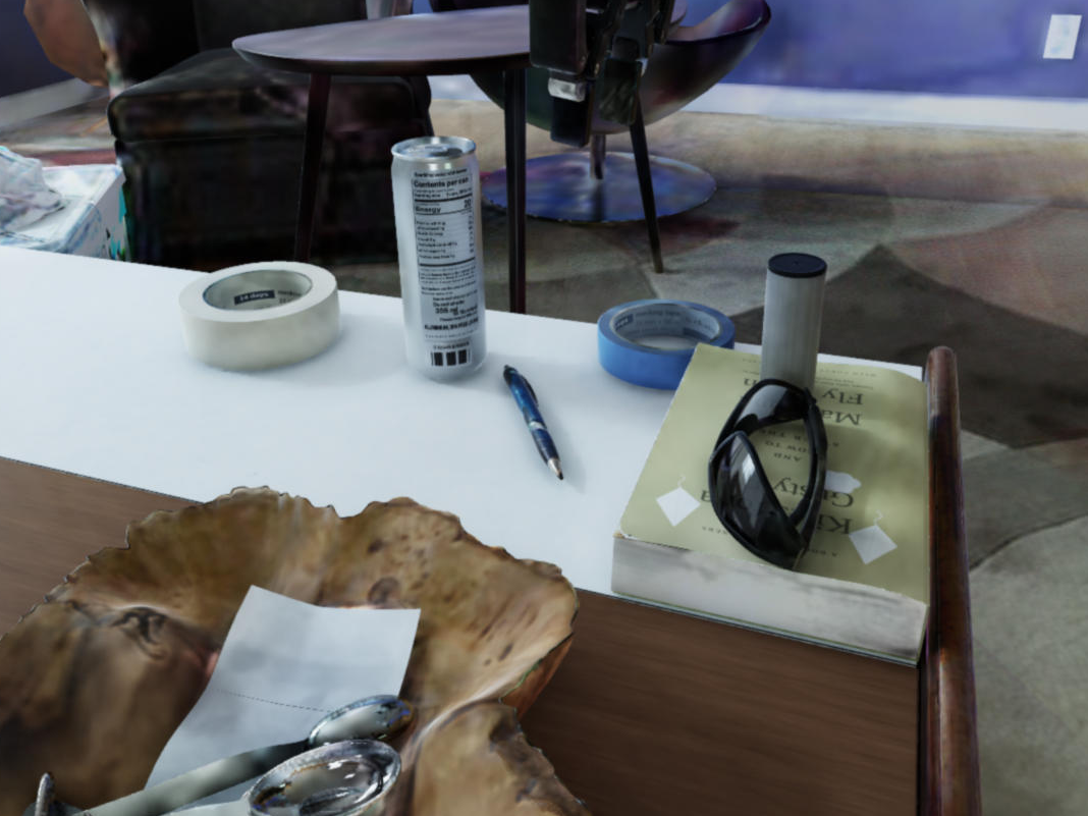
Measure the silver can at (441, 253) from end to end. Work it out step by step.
Real size ~ 16.2 cm
Endpoints: (432, 136), (452, 377)
Size in the image = sqrt((452 - 432)**2 + (377 - 136)**2) = 242 px
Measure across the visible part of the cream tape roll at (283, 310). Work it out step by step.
Real size ~ 11.2 cm
Endpoints: (182, 325), (339, 306)
Size in the image = sqrt((339 - 182)**2 + (325 - 306)**2) = 158 px
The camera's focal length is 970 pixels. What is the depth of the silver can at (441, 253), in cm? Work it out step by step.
Distance from the camera = focal length * real size / size in the image = 970 * 16.2 / 242 = 64.9 cm
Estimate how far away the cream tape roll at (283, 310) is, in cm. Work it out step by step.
Distance from the camera = focal length * real size / size in the image = 970 * 11.2 / 158 = 68.8 cm
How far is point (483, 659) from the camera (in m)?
0.39
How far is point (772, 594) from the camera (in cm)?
43.3
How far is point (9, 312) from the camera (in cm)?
79.6
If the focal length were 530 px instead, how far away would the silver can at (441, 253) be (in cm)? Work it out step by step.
Distance from the camera = focal length * real size / size in the image = 530 * 16.2 / 242 = 35.5 cm
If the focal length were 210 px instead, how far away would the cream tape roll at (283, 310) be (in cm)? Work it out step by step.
Distance from the camera = focal length * real size / size in the image = 210 * 11.2 / 158 = 14.9 cm
